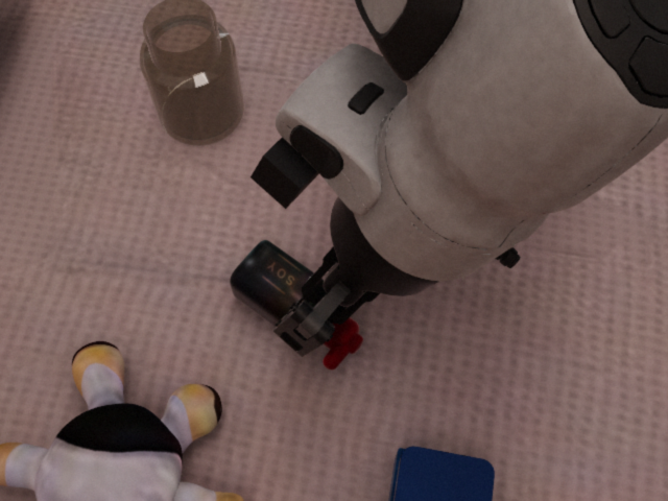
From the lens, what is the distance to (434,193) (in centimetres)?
35.1

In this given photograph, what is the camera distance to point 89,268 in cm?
63.5

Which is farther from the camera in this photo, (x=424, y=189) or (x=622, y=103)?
(x=424, y=189)

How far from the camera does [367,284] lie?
17.48 inches

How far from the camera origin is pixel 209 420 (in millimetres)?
555

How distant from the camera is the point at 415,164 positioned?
1.159 feet

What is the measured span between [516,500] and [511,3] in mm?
383

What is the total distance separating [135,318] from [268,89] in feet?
0.77

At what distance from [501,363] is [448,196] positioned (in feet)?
0.94

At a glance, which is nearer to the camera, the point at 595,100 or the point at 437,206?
the point at 595,100

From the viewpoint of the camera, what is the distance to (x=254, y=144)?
0.69 m

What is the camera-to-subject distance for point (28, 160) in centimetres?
68.0

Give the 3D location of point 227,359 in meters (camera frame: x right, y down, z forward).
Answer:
(-0.080, 0.082, 0.605)

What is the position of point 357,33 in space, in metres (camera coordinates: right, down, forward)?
(0.021, -0.196, 0.736)

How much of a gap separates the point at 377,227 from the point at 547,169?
4.22 inches

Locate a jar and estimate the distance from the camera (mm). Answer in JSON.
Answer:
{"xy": [182, 32], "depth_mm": 659}

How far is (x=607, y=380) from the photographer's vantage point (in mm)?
598

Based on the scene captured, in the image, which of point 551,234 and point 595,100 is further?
point 551,234
